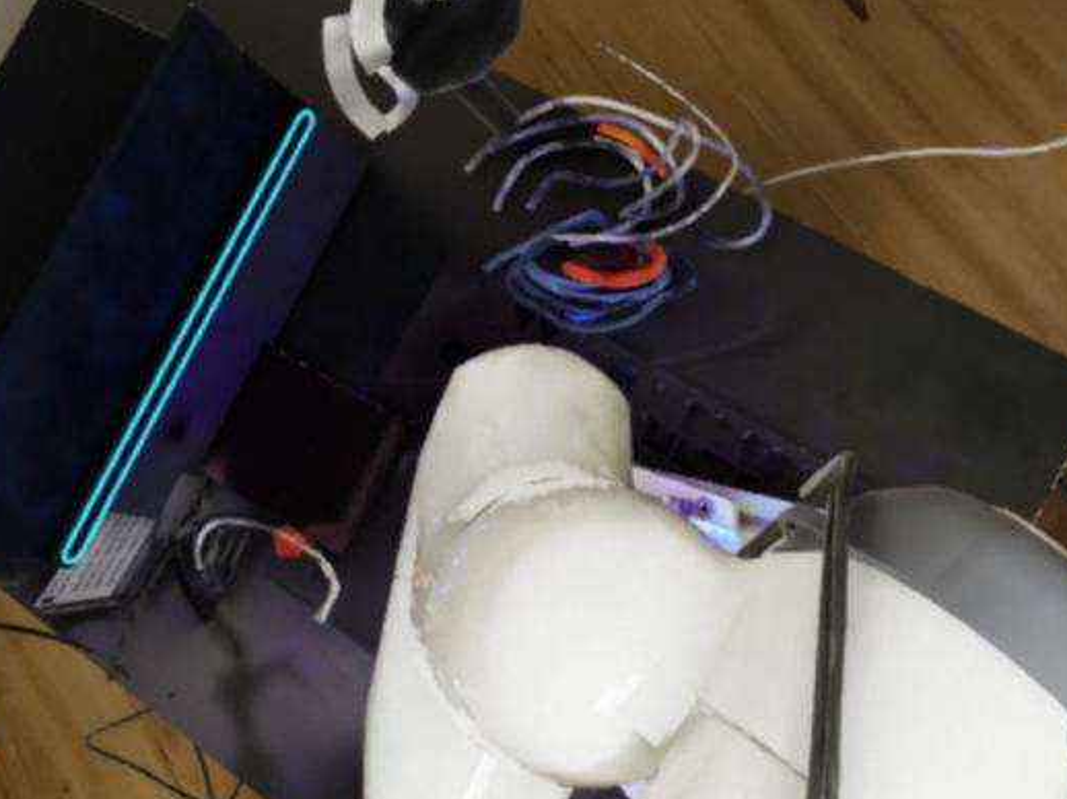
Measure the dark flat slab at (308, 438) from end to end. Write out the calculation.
Actual size ≈ 11.7 cm
Endpoints: (267, 512), (339, 383)
Size in the image = sqrt((339 - 267)^2 + (512 - 383)^2) = 148 px
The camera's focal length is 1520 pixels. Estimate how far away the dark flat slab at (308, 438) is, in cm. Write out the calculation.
Distance = focal length * actual size / size in the image = 1520 * 11.7 / 148 = 120.2 cm
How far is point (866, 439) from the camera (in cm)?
112.5
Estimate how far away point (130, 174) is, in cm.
100.4
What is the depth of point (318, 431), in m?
1.231
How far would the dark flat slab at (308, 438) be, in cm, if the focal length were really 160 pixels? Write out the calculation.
Distance = focal length * actual size / size in the image = 160 * 11.7 / 148 = 12.6 cm
